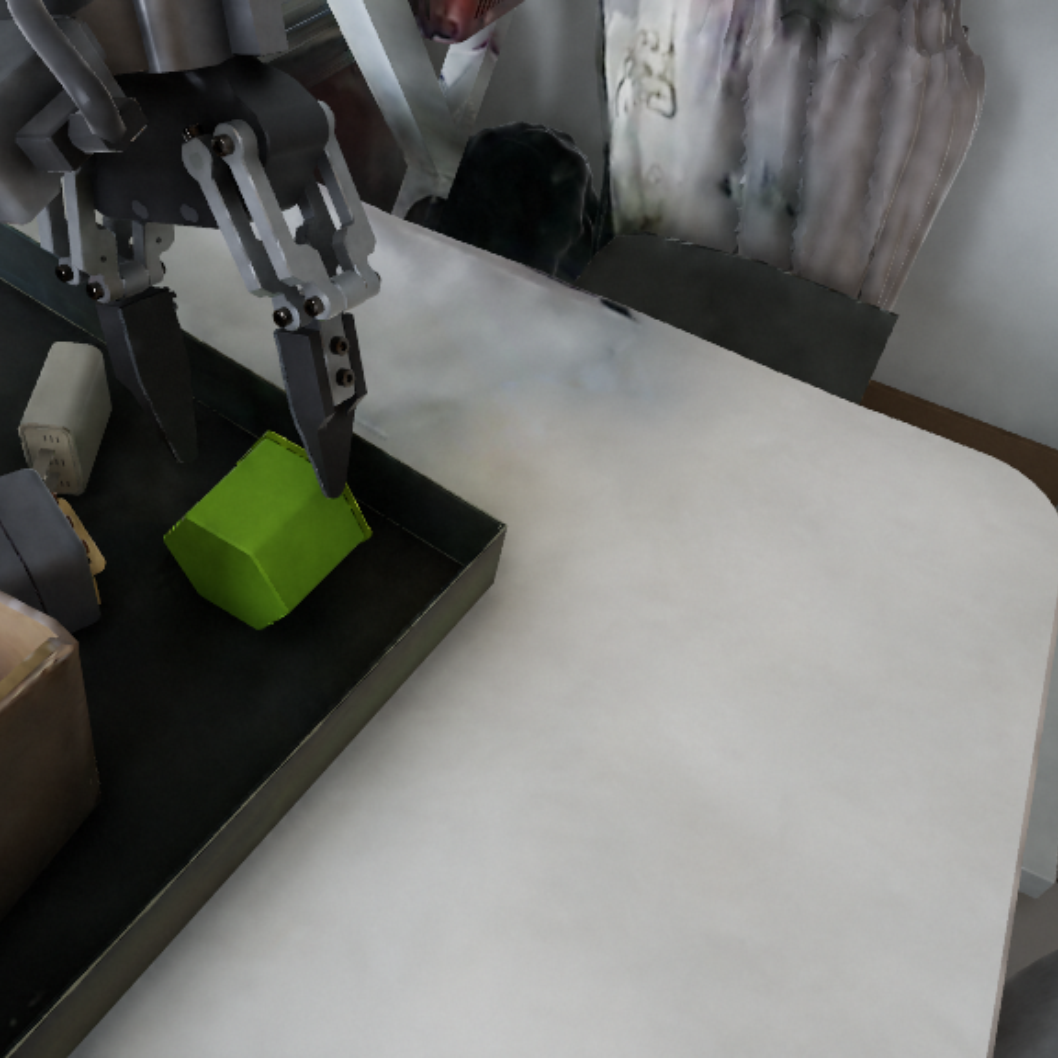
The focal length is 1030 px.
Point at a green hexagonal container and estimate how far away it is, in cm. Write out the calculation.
Pixel: (287, 537)
Opposite edges: (214, 486), (314, 587)
Size in pixels = √((314 − 214)² + (587 − 486)²) = 142 px
Real size ≈ 4.7 cm
Depth = focal length × real size ÷ size in pixels = 1030 × 4.7 ÷ 142 = 34.1 cm
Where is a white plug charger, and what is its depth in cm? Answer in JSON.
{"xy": [63, 450], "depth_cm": 36.7}
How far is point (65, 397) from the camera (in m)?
0.37
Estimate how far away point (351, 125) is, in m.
0.88
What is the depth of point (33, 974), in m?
0.28
